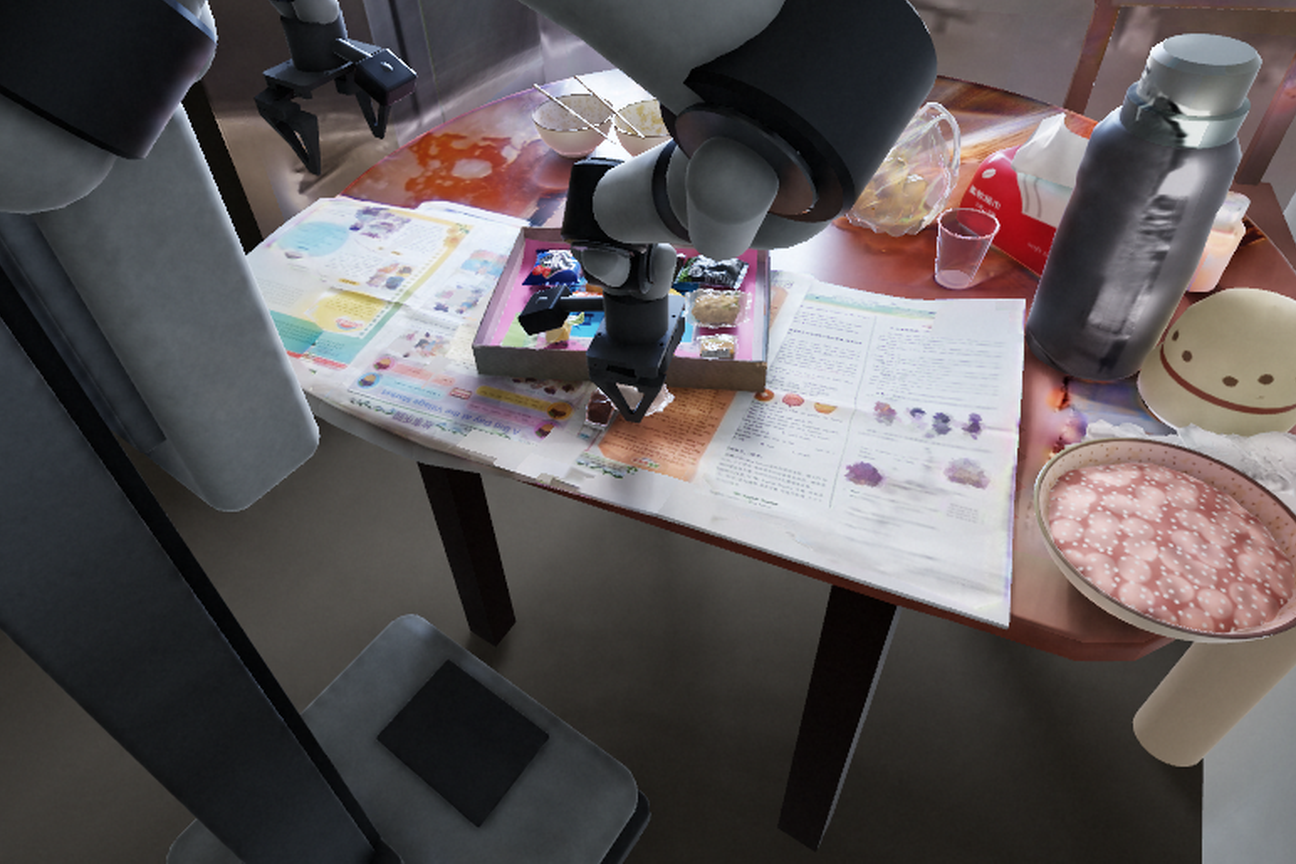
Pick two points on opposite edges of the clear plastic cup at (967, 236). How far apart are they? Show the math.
Physical span ≈ 8.8 cm
Opposite edges: (964, 288), (969, 208)
Apparent span = √((969 − 964)² + (288 − 208)²) = 80 px
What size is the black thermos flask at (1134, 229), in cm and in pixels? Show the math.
Physical span ≈ 23.2 cm
Opposite edges: (1078, 377), (1166, 146)
Apparent span = √((1166 − 1078)² + (377 − 146)²) = 247 px
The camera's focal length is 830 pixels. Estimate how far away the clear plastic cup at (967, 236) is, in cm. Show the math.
Depth = focal length × physical span ÷ apparent span = 830 × 8.8 ÷ 80 = 91.3 cm
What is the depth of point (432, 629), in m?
1.308
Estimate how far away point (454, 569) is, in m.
1.372
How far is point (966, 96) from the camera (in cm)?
127.2
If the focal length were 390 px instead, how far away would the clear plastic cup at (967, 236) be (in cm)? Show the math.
Depth = focal length × physical span ÷ apparent span = 390 × 8.8 ÷ 80 = 42.9 cm
